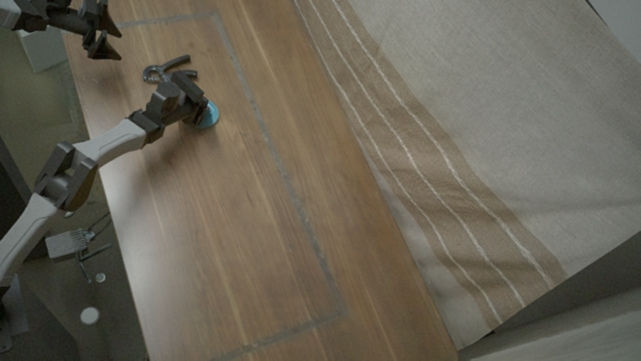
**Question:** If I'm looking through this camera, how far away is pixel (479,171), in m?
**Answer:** 1.16 metres.

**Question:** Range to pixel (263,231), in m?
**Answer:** 1.41 metres.

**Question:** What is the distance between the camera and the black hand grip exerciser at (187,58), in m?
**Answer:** 1.58 metres.

